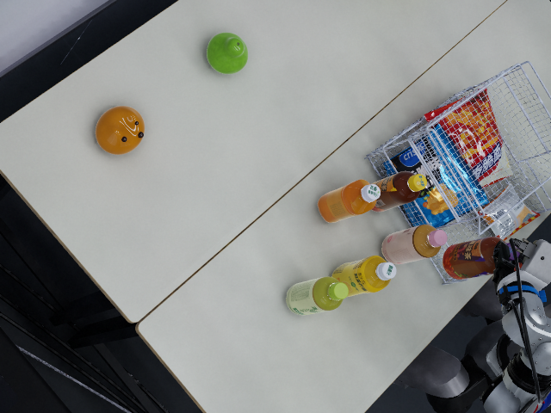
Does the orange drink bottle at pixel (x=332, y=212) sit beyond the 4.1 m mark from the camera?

nope

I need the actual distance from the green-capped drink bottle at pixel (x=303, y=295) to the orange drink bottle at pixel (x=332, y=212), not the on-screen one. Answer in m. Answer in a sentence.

The distance separating the green-capped drink bottle at pixel (x=303, y=295) and the orange drink bottle at pixel (x=332, y=212) is roughly 0.18 m.

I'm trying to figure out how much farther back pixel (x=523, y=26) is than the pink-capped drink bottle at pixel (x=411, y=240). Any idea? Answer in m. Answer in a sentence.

The camera's distance to pixel (x=523, y=26) is greater than its distance to the pink-capped drink bottle at pixel (x=411, y=240) by 0.36 m.

